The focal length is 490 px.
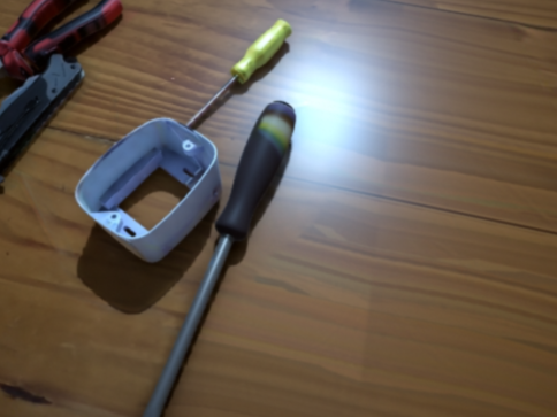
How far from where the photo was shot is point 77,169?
1.188 ft

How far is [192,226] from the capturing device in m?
0.34

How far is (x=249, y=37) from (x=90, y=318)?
267 mm

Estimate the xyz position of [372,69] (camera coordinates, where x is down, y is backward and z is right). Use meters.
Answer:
(-0.118, -0.412, 0.079)

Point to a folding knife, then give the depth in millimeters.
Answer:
(56, 79), 385 millimeters

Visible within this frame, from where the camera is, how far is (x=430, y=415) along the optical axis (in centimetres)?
29.3

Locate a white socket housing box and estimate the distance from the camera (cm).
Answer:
[172,151], 36.6 cm

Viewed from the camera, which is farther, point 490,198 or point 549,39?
point 549,39

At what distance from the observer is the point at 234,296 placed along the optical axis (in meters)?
0.32

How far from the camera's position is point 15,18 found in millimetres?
429

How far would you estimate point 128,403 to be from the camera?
291 millimetres

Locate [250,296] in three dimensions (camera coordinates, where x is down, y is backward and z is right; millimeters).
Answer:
(59, -322, -19)

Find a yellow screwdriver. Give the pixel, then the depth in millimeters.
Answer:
(260,56), 395 millimeters

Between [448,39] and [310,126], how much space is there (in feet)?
0.51

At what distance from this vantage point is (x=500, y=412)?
0.967 feet

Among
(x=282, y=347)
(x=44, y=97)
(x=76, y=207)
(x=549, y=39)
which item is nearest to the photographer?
(x=282, y=347)

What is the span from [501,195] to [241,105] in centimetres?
21.0

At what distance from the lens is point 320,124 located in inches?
15.18

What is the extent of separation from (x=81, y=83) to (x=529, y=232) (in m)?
0.36

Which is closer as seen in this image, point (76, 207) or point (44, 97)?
point (76, 207)
